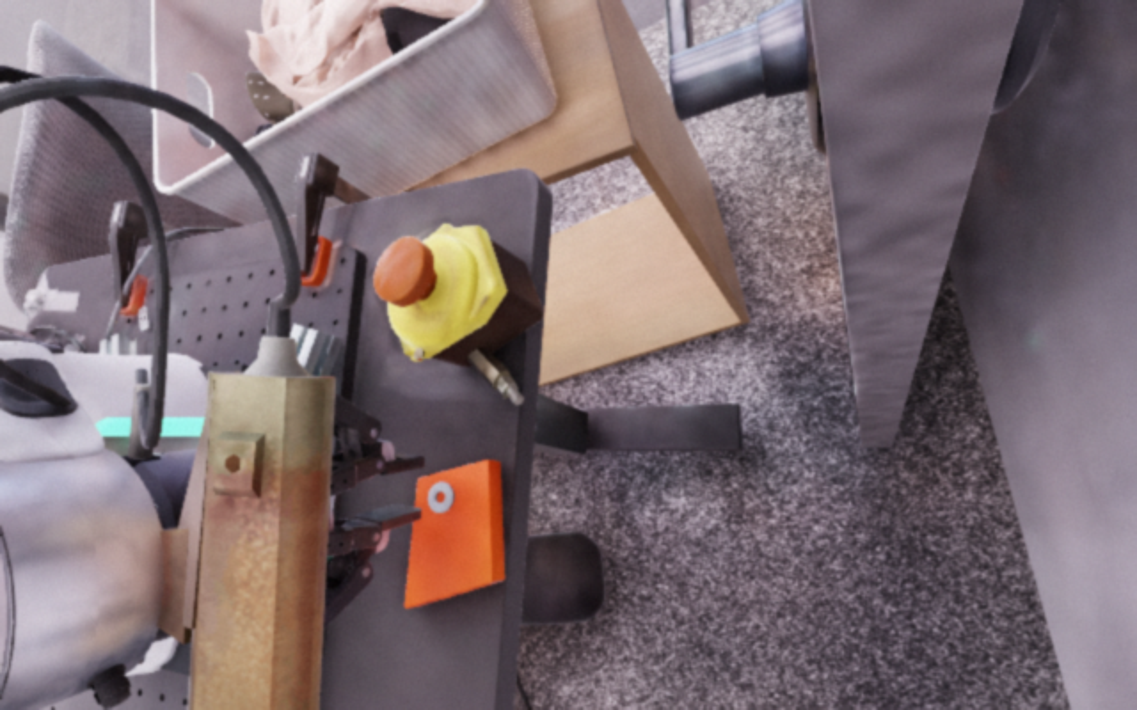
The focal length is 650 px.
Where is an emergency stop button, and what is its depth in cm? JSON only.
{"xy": [457, 281], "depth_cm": 37.4}
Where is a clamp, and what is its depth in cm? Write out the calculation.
Position in the image: (127, 233)
Opposite edges: (126, 315), (130, 200)
Size in the image = sqrt((130 - 126)**2 + (315 - 200)**2) = 115 px
Physical size ~ 10.5 cm
Depth = focal length * physical size / size in the image = 650 * 10.5 / 115 = 59.3 cm
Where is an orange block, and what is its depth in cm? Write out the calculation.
Position in the image: (464, 547)
Opposite edges: (454, 468), (454, 594)
Size in the image = 594 - 468 = 126 px
Physical size ~ 7.6 cm
Depth = focal length * physical size / size in the image = 650 * 7.6 / 126 = 39.2 cm
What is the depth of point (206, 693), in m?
0.209
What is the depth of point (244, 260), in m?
0.576
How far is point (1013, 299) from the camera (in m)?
0.734
